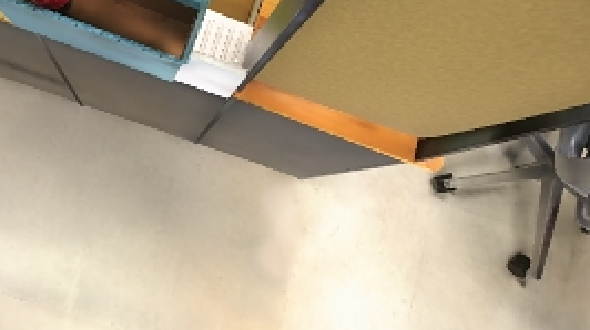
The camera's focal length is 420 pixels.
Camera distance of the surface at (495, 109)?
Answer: 563 mm.
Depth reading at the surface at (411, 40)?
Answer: 447 mm.
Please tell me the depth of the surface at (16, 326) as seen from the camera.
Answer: 1002 mm.
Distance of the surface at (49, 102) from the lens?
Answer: 1062 mm.
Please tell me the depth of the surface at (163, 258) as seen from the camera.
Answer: 1142 mm.
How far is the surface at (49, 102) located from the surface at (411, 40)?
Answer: 1011 mm.
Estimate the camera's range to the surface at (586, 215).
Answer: 1076 mm.
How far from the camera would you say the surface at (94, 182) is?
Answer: 1091 mm.
